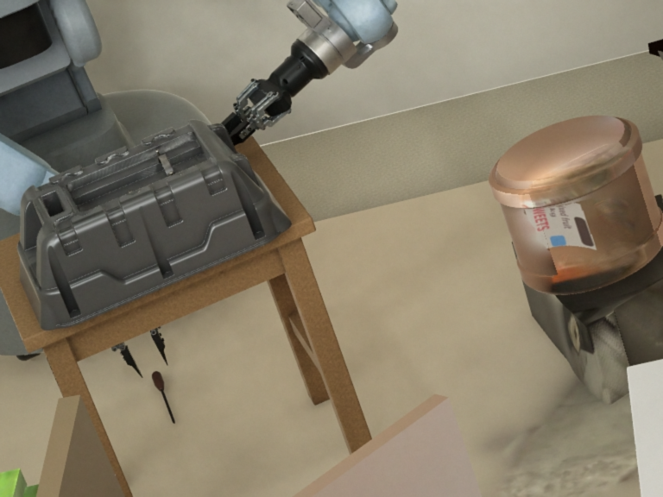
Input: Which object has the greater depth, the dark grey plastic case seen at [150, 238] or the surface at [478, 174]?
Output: The surface at [478, 174]
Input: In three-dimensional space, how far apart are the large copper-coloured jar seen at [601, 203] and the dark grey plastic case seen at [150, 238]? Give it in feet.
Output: 2.2 feet
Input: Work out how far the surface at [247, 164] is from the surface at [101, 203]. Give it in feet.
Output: 0.7 feet
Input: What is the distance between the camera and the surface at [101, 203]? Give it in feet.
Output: 11.4 feet
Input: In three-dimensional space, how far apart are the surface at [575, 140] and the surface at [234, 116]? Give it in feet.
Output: 1.7 feet
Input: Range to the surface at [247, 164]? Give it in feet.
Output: 11.2 feet
